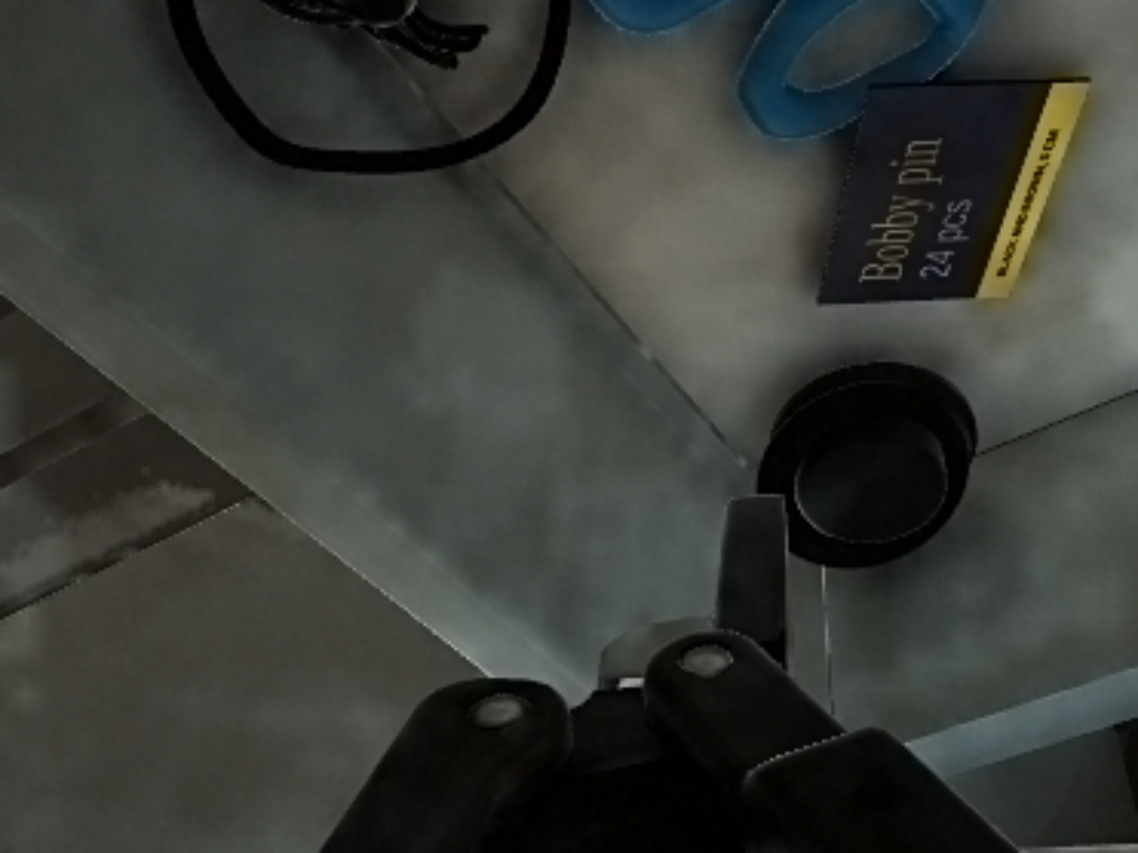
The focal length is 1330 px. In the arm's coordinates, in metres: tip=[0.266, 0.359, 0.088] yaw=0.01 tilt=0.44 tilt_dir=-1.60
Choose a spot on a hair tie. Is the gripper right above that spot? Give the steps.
Hair tie: pixel (259, 136)
Where the gripper would land: (928, 152)
Gap right in the image ≈ -0.105 m
Gap up in the image ≈ 0.025 m
Image right, in the arm's axes = (cos(yaw), sin(yaw)) = (cos(0.01), sin(0.01)) = (1.000, 0.010)
Image up, in the arm's axes = (-sin(yaw), cos(yaw)) = (-0.010, 1.000)
Move = gap right · image right + gap up · image up = -0.105 · (1.000, 0.010) + 0.025 · (-0.010, 1.000) = (-0.105, 0.024) m
Target = tip + move = (0.266, 0.359) + (-0.105, 0.024) = (0.161, 0.383) m
Distance to move = √((-0.105)² + 0.024²) = 0.108 m
Lined up (within 0.02 m)? 0.108 ≥ 0.02, so no
